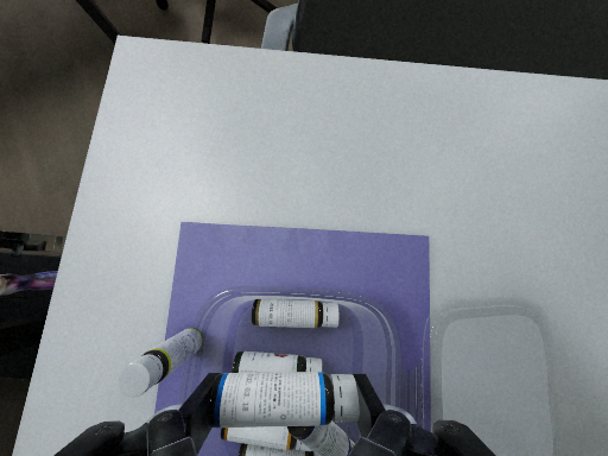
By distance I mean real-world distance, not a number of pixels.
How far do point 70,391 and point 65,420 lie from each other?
26 millimetres

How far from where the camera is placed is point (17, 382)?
36.31 inches

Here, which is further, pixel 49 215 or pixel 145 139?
pixel 49 215

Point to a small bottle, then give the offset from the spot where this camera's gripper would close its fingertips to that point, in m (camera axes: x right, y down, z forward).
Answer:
(272, 403), offset (-0.006, -0.007, -0.026)

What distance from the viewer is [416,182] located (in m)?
0.251

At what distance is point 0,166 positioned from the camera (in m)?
1.047

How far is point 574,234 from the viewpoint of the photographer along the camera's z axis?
0.242m

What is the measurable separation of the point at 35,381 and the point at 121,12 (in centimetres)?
165.7

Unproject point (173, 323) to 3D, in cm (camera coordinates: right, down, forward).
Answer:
(-12.9, 9.5, 23.1)

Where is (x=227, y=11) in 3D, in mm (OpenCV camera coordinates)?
(-378, -1069, 1147)

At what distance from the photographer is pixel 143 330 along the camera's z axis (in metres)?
0.233

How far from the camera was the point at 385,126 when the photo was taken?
26.0 cm

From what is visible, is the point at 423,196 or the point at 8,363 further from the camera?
the point at 8,363

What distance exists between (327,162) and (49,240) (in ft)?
1.293

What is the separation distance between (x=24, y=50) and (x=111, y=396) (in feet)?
5.895

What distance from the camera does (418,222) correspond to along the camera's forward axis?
0.245 m

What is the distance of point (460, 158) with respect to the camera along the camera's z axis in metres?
0.254

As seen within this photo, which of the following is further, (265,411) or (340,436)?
(340,436)
